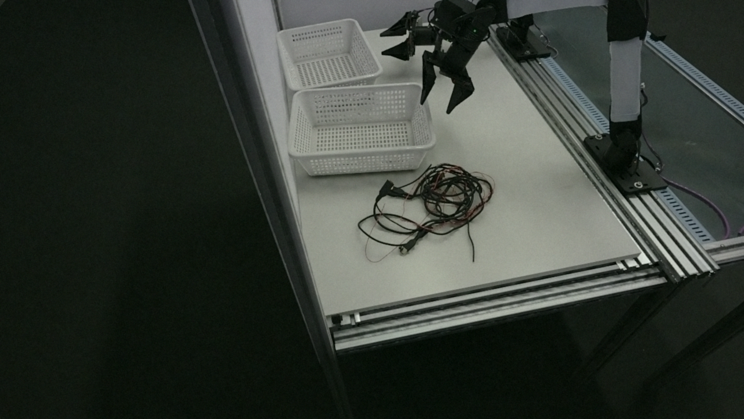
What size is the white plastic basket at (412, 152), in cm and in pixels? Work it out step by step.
Actual size ≈ 35.6 cm
Edges: (288, 133), (432, 124)
Size in the image = √((432 - 288)² + (133 - 124)²) = 144 px
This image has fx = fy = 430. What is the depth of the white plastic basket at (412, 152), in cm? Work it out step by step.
Depth = focal length × actual size / size in the image = 430 × 35.6 / 144 = 106.3 cm
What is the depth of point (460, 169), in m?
1.033
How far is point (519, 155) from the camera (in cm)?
111.7
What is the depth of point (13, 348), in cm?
165.0
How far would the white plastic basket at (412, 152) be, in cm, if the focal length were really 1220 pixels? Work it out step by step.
Depth = focal length × actual size / size in the image = 1220 × 35.6 / 144 = 301.6 cm
